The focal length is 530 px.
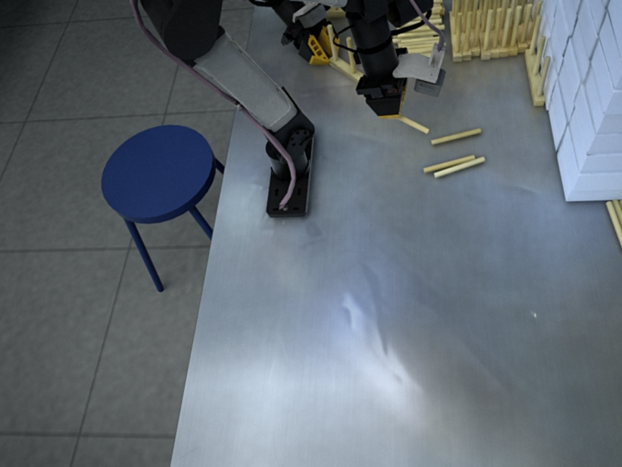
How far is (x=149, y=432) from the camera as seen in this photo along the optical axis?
1.53 meters

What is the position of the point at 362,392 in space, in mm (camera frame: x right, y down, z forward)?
(74, 225, 751)

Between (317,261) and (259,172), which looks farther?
(259,172)

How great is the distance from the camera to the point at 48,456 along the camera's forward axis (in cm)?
155.5

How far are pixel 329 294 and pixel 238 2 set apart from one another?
6.523 ft

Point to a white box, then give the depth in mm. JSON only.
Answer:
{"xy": [611, 139], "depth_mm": 703}

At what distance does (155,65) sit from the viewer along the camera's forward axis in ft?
7.57

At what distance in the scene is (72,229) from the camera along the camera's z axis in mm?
1944

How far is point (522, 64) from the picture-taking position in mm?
998

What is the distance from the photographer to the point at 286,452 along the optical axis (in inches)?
28.79

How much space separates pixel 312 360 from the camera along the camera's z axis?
0.79m

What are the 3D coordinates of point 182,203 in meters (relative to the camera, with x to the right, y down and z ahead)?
(-0.320, -0.075, 1.357)

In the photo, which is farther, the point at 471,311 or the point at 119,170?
the point at 119,170

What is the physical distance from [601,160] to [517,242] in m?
0.17

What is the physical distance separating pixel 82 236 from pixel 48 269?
15.3cm

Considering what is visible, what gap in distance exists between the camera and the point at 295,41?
42.61 inches

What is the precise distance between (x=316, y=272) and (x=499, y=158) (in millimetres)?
376
